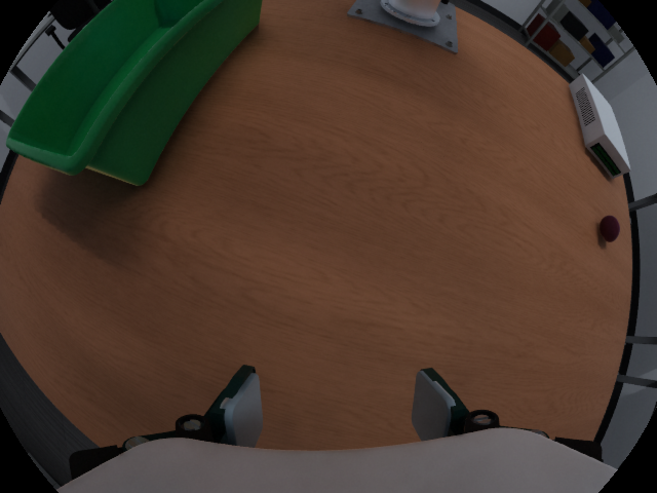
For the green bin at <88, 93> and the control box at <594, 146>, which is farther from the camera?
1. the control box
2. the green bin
1. the control box

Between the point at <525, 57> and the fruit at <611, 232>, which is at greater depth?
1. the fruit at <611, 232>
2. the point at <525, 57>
2. the point at <525, 57>

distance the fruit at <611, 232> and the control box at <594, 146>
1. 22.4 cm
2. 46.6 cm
1. 22.4 cm

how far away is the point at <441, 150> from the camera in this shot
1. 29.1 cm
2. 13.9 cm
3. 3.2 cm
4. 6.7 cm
1. 29.1 cm

